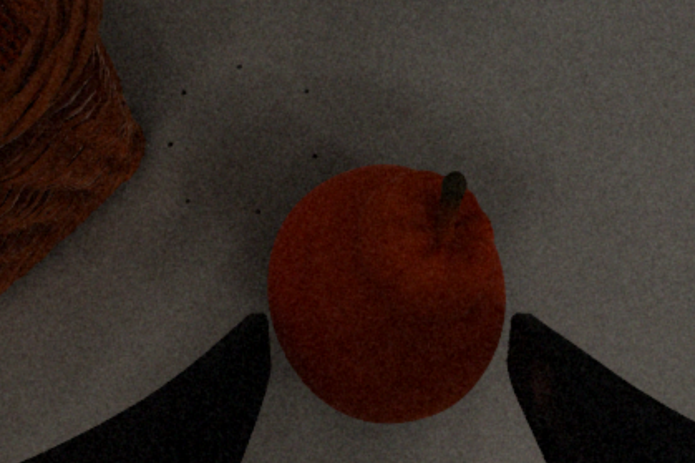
**Question:** Quick one: is the orange under 0.03 m wide? Format: JSON
**Answer:** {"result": false}

